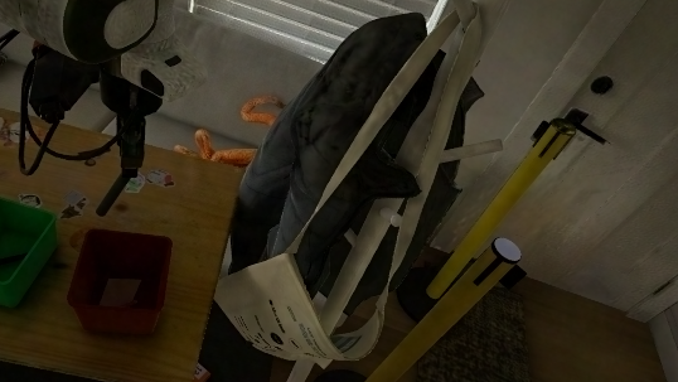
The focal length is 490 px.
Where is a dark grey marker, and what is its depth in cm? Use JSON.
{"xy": [111, 194], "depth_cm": 72.3}
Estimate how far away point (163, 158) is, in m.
1.024
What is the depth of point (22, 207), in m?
0.782
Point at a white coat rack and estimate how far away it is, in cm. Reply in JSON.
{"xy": [343, 289], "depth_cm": 92.7}
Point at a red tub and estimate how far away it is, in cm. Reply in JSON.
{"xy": [82, 295], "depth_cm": 73.5}
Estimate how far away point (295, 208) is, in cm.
81.1
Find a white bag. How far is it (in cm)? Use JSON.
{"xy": [285, 332], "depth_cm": 88.3}
